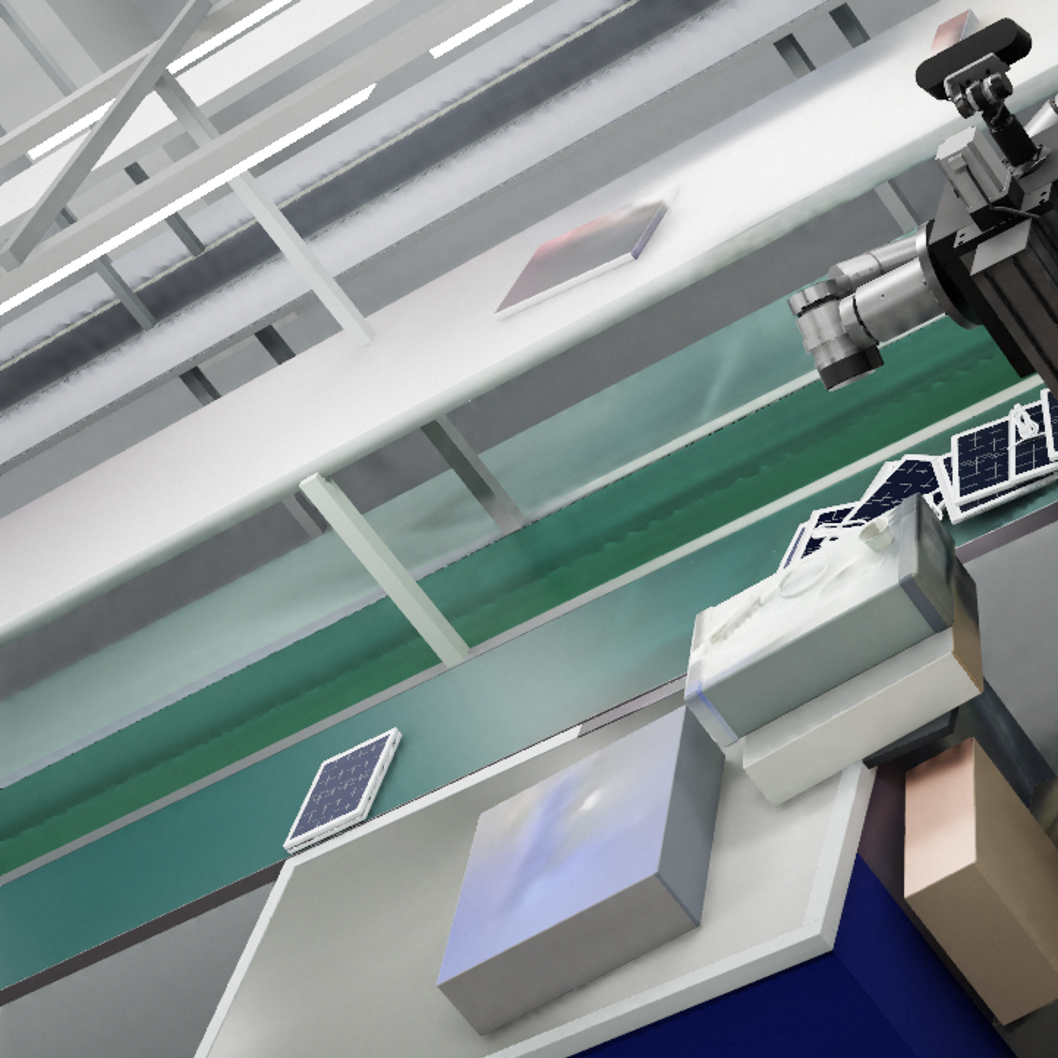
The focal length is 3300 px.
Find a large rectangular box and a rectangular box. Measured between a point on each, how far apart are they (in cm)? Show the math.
Large rectangular box: pixel (604, 866), depth ≈ 434.6 cm
Rectangular box: pixel (783, 742), depth ≈ 437.9 cm
Difference in the image plane ≈ 28.6 cm
Depth difference = 437.9 − 434.6 = 3.3 cm
Distance = √(difference in the image plane² + depth difference²) = √(28.6² + 3.3²) = 28.8 cm
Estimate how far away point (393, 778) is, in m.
5.261
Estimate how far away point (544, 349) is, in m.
5.121
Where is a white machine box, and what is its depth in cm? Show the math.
Position in the image: (770, 638)
Edge pixels: (684, 697), (955, 547)
Size in the image = √((955 − 684)² + (697 − 547)²) = 310 px
True size ≈ 42.1 cm
Depth = focal length × true size / size in the image = 3300 × 42.1 / 310 = 448.2 cm
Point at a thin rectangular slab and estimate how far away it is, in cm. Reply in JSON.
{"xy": [579, 252], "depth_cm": 528.3}
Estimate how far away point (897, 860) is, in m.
4.351
